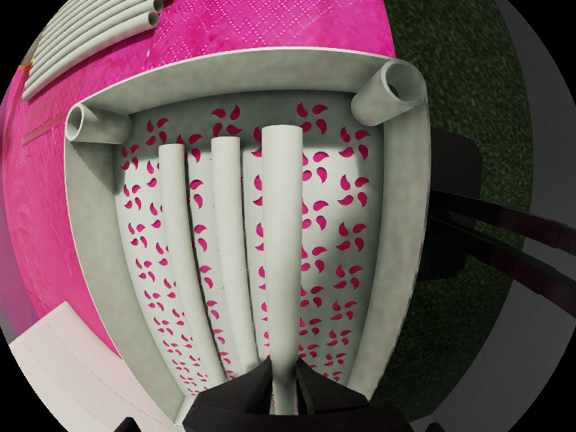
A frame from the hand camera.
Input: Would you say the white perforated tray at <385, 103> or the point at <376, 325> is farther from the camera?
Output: point at <376, 325>
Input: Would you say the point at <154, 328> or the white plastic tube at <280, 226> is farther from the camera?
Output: point at <154, 328>
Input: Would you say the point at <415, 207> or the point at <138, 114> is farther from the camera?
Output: point at <138, 114>
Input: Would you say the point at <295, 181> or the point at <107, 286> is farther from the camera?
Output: point at <107, 286>
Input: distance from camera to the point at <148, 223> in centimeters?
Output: 14.0
